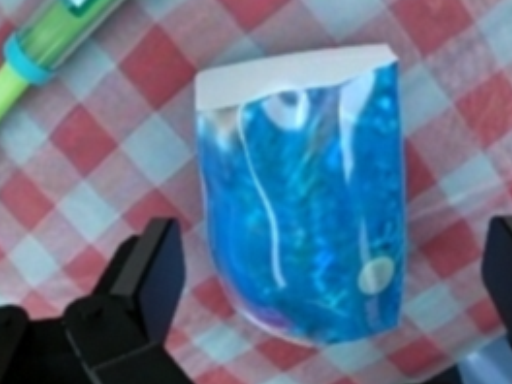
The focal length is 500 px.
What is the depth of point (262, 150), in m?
0.185
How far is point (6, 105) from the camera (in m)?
0.225
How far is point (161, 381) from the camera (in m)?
0.066
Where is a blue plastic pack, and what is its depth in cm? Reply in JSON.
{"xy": [278, 132], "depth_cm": 18.4}
